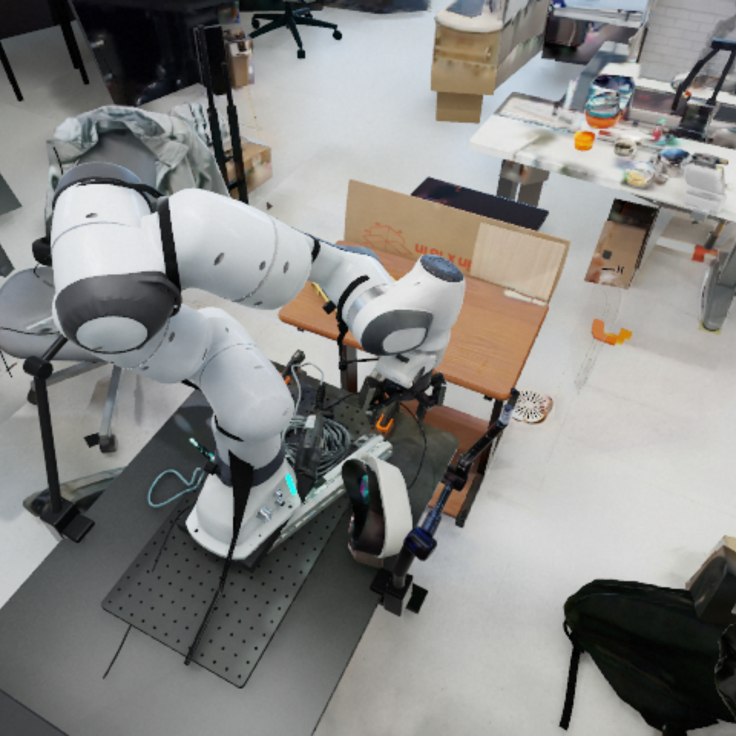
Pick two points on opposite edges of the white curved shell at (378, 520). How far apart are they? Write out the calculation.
Actual span ≈ 19.4 cm
Edge pixels: (372, 457), (383, 562)
Span in the image = √((383 - 372)² + (562 - 457)²) = 106 px
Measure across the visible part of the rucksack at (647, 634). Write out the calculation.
Actual span ≈ 35.0 cm
Edge pixels: (647, 584), (647, 725)
Span in the image = 725 - 584 = 141 px
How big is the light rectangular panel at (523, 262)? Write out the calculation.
Actual span ≈ 21.3 cm
Edge pixels: (475, 246), (556, 273)
Span in the image = √((556 - 475)² + (273 - 246)²) = 85 px
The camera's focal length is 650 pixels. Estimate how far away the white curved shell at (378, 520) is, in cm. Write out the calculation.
Depth = focal length · actual span / span in the image = 650 · 19.4 / 106 = 119.0 cm
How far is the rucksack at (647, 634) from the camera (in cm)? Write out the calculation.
Depth = focal length · actual span / span in the image = 650 · 35.0 / 141 = 161.3 cm
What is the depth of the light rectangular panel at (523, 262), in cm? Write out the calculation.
Depth = focal length · actual span / span in the image = 650 · 21.3 / 85 = 162.9 cm
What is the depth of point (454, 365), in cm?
148.3
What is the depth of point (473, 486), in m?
2.057
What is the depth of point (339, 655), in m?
1.106
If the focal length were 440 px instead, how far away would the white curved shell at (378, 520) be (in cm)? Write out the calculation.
Depth = focal length · actual span / span in the image = 440 · 19.4 / 106 = 80.5 cm
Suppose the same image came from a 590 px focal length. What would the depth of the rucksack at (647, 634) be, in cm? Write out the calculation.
Depth = focal length · actual span / span in the image = 590 · 35.0 / 141 = 146.5 cm
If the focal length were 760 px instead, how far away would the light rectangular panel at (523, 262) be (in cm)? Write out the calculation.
Depth = focal length · actual span / span in the image = 760 · 21.3 / 85 = 190.4 cm
